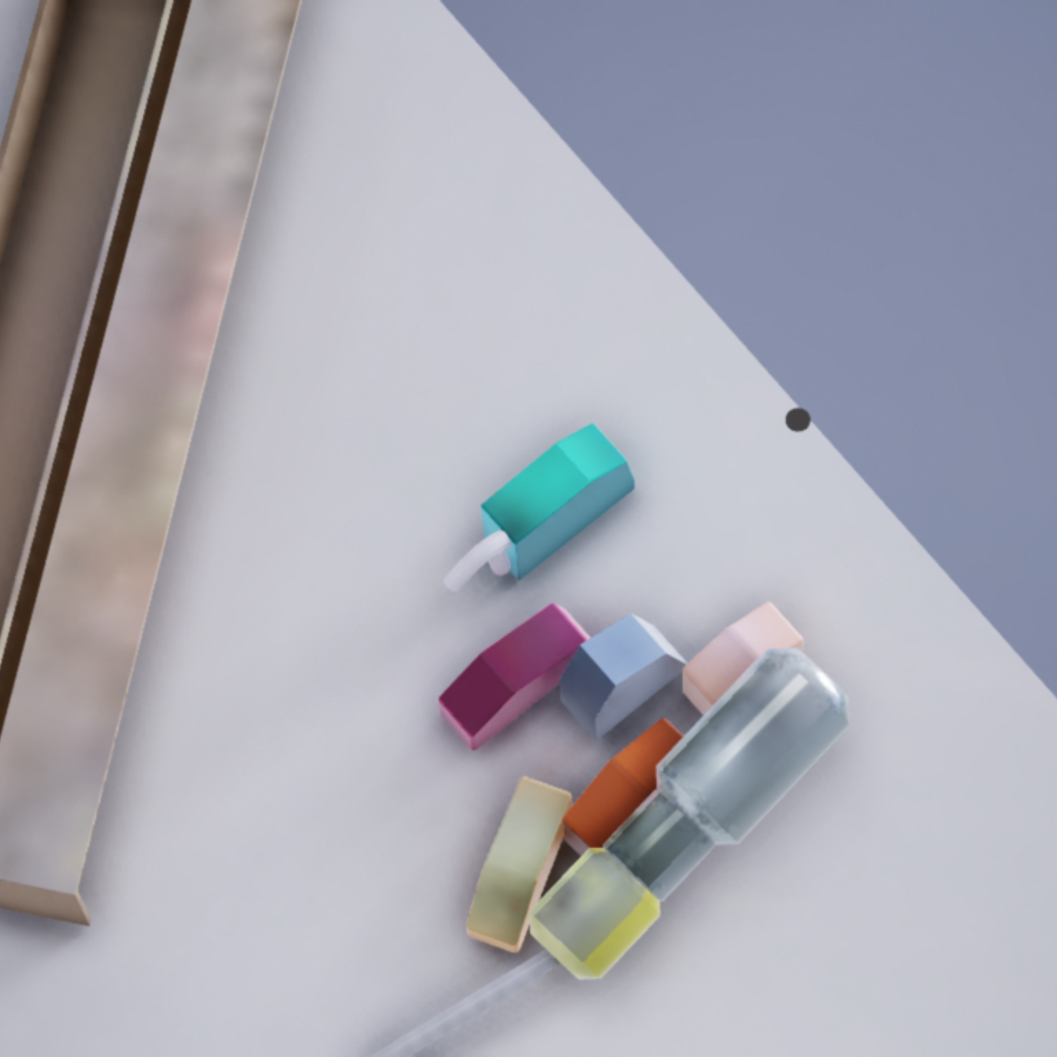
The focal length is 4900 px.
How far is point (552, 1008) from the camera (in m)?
0.97
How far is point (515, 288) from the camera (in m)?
1.02
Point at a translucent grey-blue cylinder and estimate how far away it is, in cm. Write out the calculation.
Position in the image: (692, 797)
Edge pixels: (585, 852), (655, 920)
Span in pixels = √((655 − 585)² + (920 − 852)²) = 98 px
Actual span ≈ 1.9 cm
Distance = focal length × actual span ÷ span in pixels = 4900 × 1.9 ÷ 98 = 95.0 cm
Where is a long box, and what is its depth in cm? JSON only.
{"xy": [141, 158], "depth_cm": 101.5}
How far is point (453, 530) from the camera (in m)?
1.00
